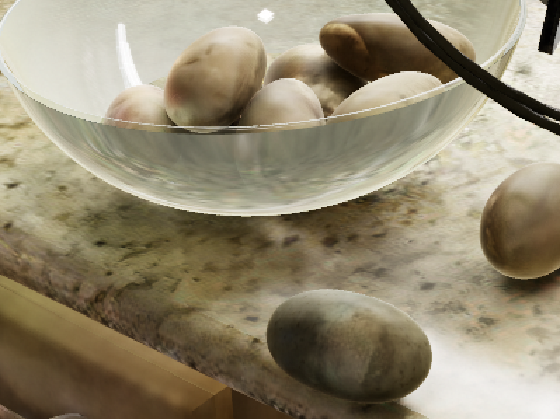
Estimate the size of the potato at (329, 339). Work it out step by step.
Actual size ≈ 7.9 cm
Edges: (269, 319), (429, 372)
Size in pixels = √((429 - 269)² + (372 - 319)²) = 169 px
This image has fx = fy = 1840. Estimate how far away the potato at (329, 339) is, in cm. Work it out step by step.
Depth = focal length × actual size / size in pixels = 1840 × 7.9 / 169 = 86.0 cm
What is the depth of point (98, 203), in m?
1.04
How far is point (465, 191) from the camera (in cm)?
102.3
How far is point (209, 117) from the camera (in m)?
0.97
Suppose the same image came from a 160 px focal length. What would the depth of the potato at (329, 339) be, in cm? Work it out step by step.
Depth = focal length × actual size / size in pixels = 160 × 7.9 / 169 = 7.5 cm
